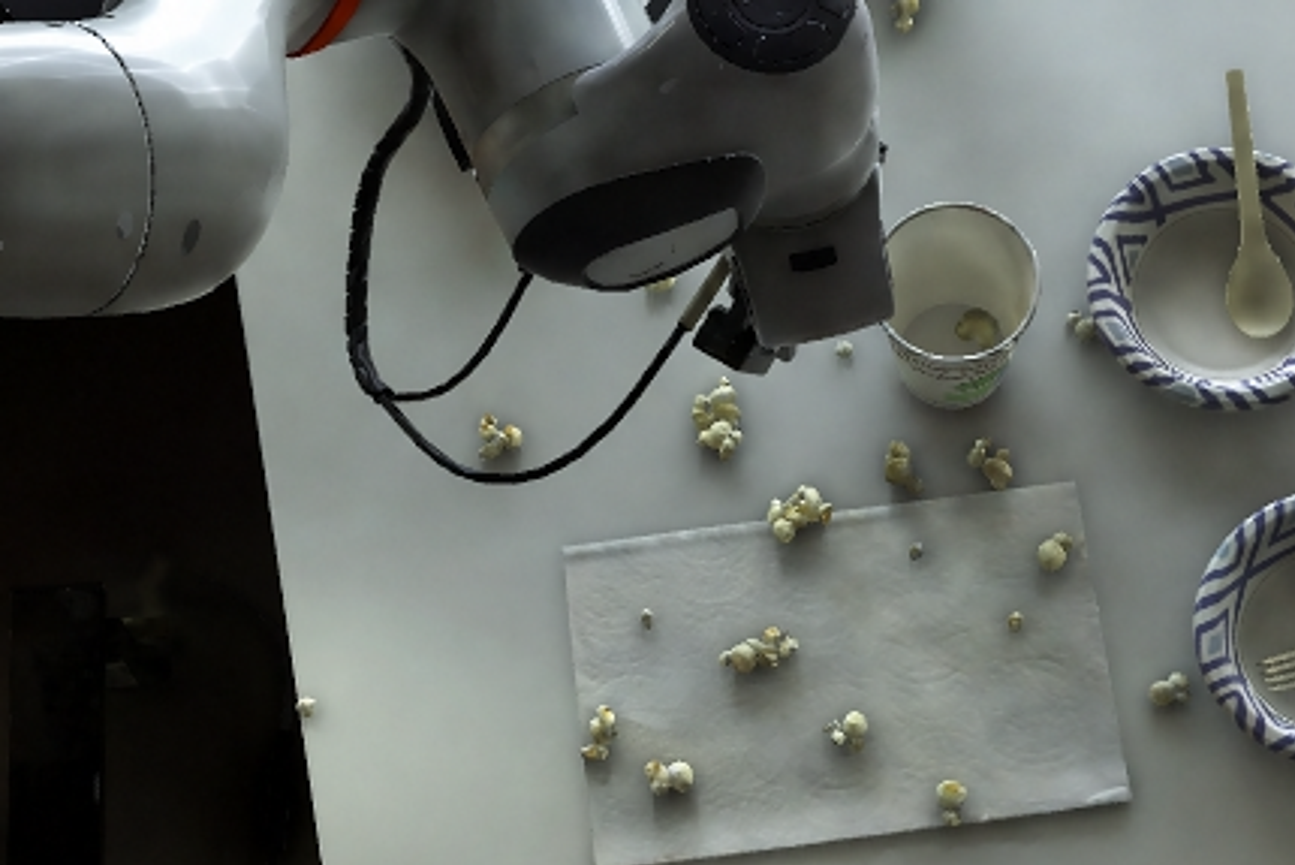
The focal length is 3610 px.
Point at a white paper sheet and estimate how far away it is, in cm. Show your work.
Pixel: (844, 610)
Opposite edges: (578, 710), (1101, 640)
Apparent span = √((1101 - 578)² + (710 - 640)²) = 528 px
Actual span ≈ 28.0 cm
Distance = focal length × actual span / apparent span = 3610 × 28.0 / 528 = 191.4 cm
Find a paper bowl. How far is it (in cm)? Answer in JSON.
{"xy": [1263, 616], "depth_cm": 193.1}
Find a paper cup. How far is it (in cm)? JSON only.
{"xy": [932, 293], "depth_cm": 195.8}
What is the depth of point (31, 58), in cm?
130.4
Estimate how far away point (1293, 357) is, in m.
1.96
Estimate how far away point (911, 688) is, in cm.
191.6
